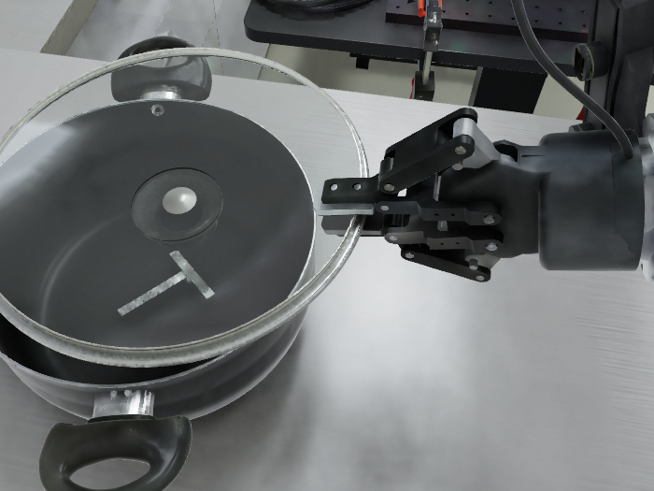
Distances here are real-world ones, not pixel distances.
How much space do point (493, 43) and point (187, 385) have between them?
51.6 cm

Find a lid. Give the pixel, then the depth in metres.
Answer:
(100, 198), 0.420 metres

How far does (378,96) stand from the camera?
26.28 inches

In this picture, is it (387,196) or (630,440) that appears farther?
(630,440)

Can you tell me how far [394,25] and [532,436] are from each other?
0.468 metres

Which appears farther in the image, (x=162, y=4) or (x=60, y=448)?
(x=162, y=4)

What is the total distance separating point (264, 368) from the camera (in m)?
0.439

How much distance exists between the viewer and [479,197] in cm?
34.2

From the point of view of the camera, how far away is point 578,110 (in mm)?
1981

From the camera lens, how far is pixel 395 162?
1.123 ft

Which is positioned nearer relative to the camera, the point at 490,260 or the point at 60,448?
the point at 60,448

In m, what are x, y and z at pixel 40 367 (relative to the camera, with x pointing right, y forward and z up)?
(-0.212, 0.477, -0.090)

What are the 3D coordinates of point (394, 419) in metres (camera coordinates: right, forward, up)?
(0.049, 0.472, -0.126)

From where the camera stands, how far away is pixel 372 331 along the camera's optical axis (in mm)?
512

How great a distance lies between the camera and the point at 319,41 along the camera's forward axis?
0.721 m

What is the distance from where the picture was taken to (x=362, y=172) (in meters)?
0.400

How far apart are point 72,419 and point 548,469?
1.112 feet

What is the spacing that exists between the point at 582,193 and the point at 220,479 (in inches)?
11.78
